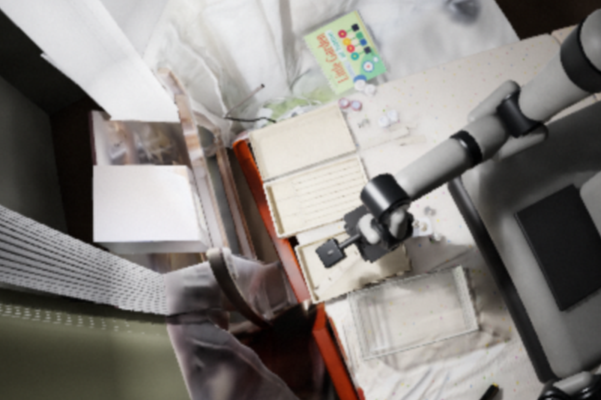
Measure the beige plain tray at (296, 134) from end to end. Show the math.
Physical size ≈ 22.5 cm
Endpoints: (255, 158), (346, 127)
Size in pixels = sqrt((346 - 255)^2 + (158 - 127)^2) = 96 px
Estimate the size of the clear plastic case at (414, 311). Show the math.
Physical size ≈ 24.2 cm
Endpoints: (354, 327), (471, 297)
Size in pixels = sqrt((471 - 354)^2 + (327 - 297)^2) = 121 px
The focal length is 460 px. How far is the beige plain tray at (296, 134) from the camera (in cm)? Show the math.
Distance from the camera = focal length * physical size / size in pixels = 460 * 22.5 / 96 = 107.8 cm
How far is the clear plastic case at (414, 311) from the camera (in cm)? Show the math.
Distance from the camera = focal length * physical size / size in pixels = 460 * 24.2 / 121 = 92.0 cm
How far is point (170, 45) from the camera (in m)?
0.817
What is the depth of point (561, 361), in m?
0.725
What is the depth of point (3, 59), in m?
1.383
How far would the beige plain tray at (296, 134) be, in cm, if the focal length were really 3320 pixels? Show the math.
Distance from the camera = focal length * physical size / size in pixels = 3320 * 22.5 / 96 = 778.1 cm
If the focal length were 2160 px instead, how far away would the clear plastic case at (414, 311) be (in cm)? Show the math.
Distance from the camera = focal length * physical size / size in pixels = 2160 * 24.2 / 121 = 432.0 cm
